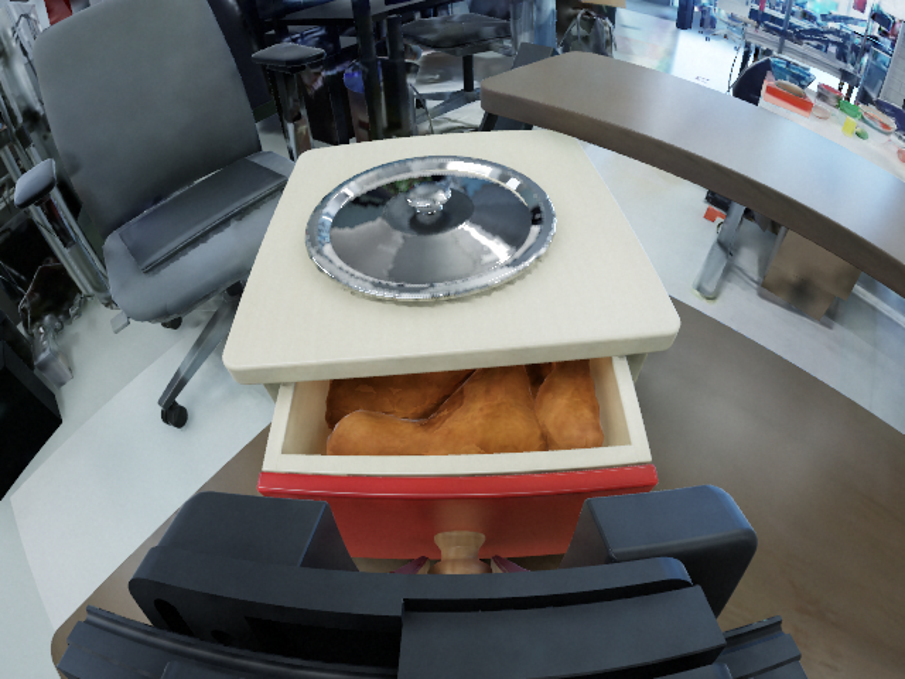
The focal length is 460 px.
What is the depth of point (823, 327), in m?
1.166
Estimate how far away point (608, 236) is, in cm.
16.3
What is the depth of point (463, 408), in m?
0.160
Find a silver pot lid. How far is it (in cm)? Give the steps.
Location: (427, 229)
Opposite edges: (305, 228), (555, 228)
Size in pixels = 555 - 305 = 250 px
Actual size: about 9.6 cm
Depth = focal length * actual size / size in pixels = 460 * 9.6 / 250 = 17.7 cm
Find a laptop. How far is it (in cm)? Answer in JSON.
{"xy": [231, 198], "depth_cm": 84.2}
